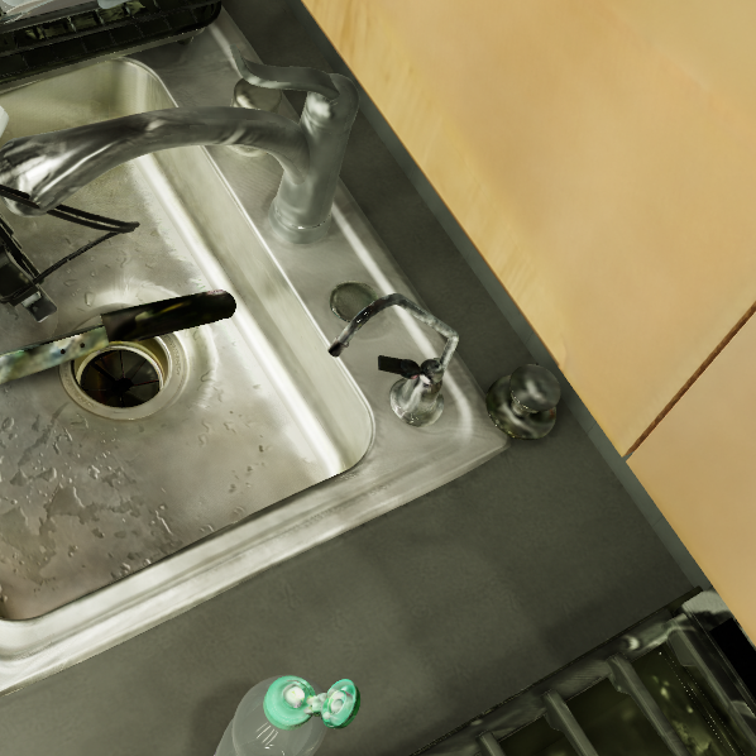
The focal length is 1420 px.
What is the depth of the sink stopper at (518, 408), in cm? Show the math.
Physical span ≈ 6.4 cm
Edge pixels: (494, 423), (560, 384)
Span in the image = √((560 − 494)² + (423 − 384)²) = 77 px
Depth = focal length × physical span / span in the image = 1420 × 6.4 / 77 = 118.0 cm
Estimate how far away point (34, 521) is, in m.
1.232
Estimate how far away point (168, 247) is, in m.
1.376
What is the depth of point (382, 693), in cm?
108.6
